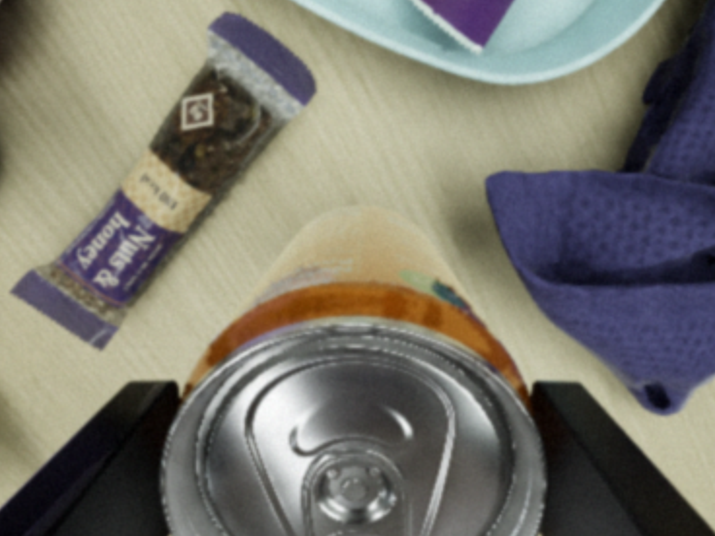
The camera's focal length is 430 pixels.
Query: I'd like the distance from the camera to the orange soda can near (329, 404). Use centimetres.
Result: 5.8 centimeters from the camera.
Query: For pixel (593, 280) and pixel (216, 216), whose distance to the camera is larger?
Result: Pixel (216, 216) lies farther out.
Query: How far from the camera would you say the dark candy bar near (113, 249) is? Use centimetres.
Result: The depth is 18.4 centimeters.
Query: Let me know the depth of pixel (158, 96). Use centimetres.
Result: Maybe 18.9 centimeters.
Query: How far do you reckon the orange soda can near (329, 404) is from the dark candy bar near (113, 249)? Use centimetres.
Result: Straight line: 16.1 centimeters.
